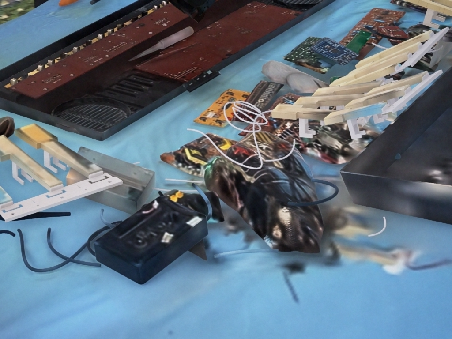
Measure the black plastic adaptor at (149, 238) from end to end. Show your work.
True size ≈ 11.8 cm
Opposite edges: (110, 268), (190, 208)
Apparent size = √((190 - 110)² + (268 - 208)²) = 100 px
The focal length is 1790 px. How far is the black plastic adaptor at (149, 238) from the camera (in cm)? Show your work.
Distance = focal length × true size / apparent size = 1790 × 11.8 / 100 = 211.2 cm
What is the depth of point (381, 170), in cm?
219.6
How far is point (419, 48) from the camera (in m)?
2.350
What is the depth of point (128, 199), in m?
2.104
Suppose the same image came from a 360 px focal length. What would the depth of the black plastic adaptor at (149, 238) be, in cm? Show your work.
Distance = focal length × true size / apparent size = 360 × 11.8 / 100 = 42.5 cm
